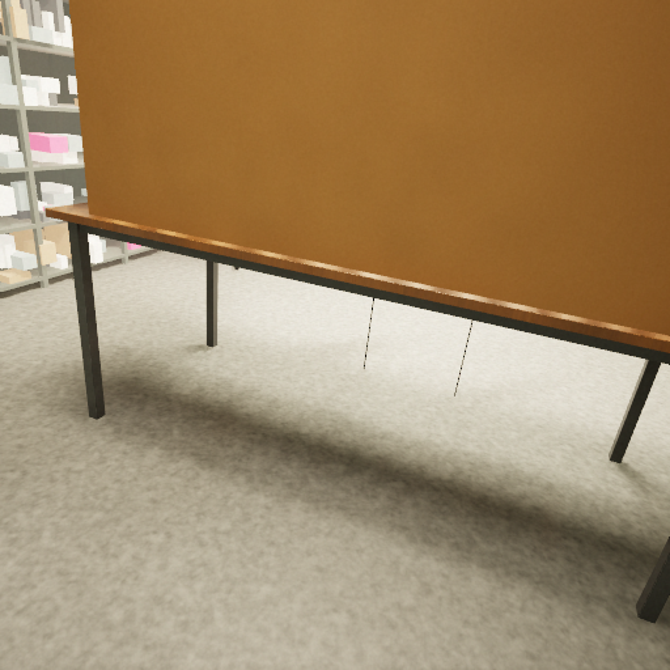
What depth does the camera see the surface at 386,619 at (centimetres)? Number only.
121
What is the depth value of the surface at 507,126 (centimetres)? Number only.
101
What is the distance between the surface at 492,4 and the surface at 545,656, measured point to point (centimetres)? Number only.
140
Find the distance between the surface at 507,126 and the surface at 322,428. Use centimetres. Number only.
125
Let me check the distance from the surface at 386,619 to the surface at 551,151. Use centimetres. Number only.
111
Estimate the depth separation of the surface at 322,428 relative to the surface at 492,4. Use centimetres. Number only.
96
